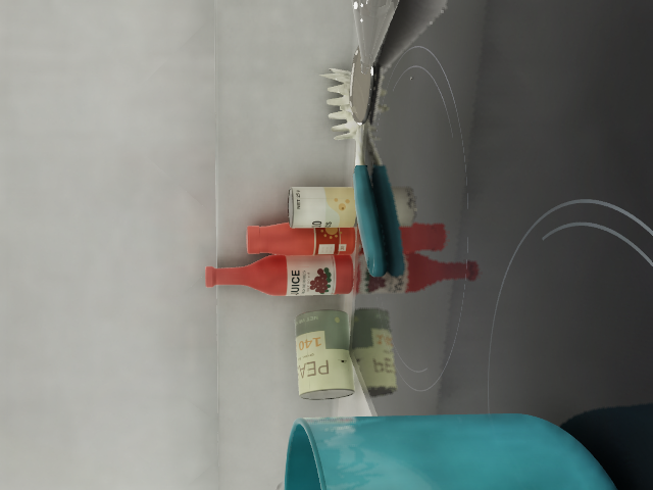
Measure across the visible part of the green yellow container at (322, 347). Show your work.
Actual size ≈ 6.9 cm
Edges: (320, 310), (327, 398)
Size in the image = √((327 − 320)² + (398 − 310)²) = 88 px
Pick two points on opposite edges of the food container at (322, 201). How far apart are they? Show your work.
Actual size ≈ 2.9 cm
Edges: (322, 187), (322, 227)
Size in the image = 227 − 187 = 40 px
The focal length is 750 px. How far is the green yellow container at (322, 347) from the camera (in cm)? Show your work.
Depth = focal length × actual size / size in the image = 750 × 6.9 / 88 = 58.8 cm
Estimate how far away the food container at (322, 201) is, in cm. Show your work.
Depth = focal length × actual size / size in the image = 750 × 2.9 / 40 = 54.4 cm
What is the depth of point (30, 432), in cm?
61.4
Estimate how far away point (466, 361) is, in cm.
30.7
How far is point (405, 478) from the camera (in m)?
0.179
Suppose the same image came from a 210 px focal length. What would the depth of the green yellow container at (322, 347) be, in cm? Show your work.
Depth = focal length × actual size / size in the image = 210 × 6.9 / 88 = 16.5 cm
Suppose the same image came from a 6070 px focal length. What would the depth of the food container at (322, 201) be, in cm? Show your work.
Depth = focal length × actual size / size in the image = 6070 × 2.9 / 40 = 440.1 cm
